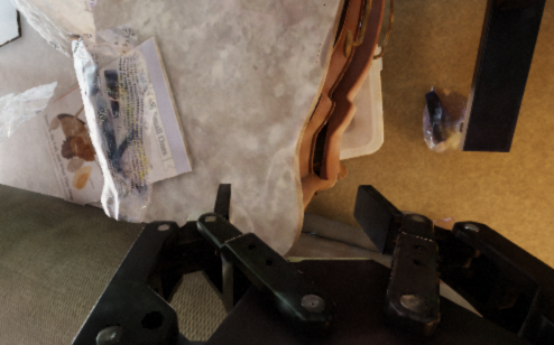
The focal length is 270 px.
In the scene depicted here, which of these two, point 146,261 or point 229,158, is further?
point 229,158

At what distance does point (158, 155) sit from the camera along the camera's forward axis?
304mm

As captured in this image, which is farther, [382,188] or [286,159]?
[382,188]

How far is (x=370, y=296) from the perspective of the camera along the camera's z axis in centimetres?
8.3

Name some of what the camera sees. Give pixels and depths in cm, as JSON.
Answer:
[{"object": "small plastic bag", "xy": [436, 128], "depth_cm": 66.9}, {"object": "crumpled clear plastic packaging", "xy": [128, 136], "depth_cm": 27.6}]

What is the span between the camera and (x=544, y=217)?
0.684m

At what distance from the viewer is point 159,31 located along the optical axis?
0.935 ft

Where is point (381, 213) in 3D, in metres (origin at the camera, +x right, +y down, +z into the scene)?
(0.049, 0.020, 0.139)

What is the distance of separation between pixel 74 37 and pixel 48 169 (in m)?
0.233

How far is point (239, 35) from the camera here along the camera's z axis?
0.261 meters

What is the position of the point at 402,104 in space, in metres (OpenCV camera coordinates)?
(0.302, -0.167, 0.726)

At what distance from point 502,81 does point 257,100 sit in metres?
0.547

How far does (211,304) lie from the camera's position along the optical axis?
212mm

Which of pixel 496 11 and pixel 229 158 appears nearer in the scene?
pixel 229 158

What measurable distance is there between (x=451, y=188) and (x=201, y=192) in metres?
0.659

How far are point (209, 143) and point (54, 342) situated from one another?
22.2 cm

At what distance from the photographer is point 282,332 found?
0.223 ft

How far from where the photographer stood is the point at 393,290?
0.255 ft
